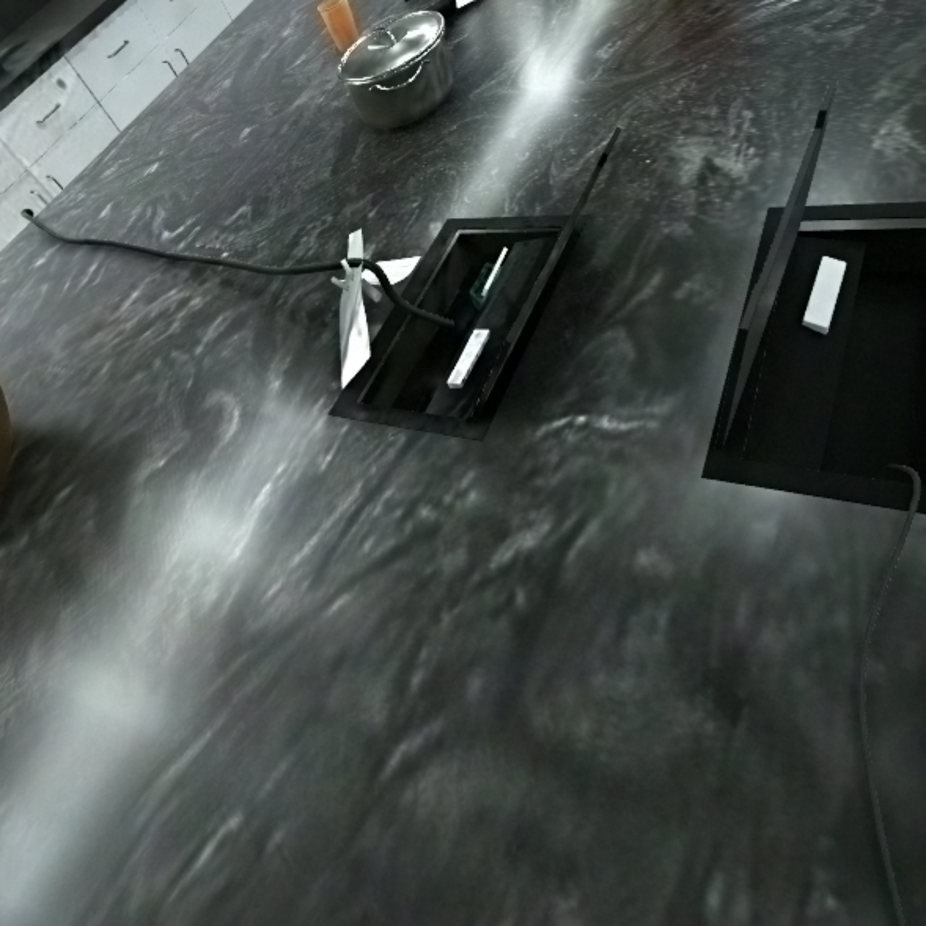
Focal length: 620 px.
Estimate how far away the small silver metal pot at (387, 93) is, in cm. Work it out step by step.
True size ≈ 11.0 cm
Edge pixels: (355, 108), (449, 63)
Size in the image = √((449 - 355)² + (108 - 63)²) = 104 px
Depth = focal length × true size / size in the image = 620 × 11.0 / 104 = 65.6 cm
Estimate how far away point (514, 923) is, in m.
0.256
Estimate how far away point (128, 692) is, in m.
0.385
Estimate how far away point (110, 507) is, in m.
0.488
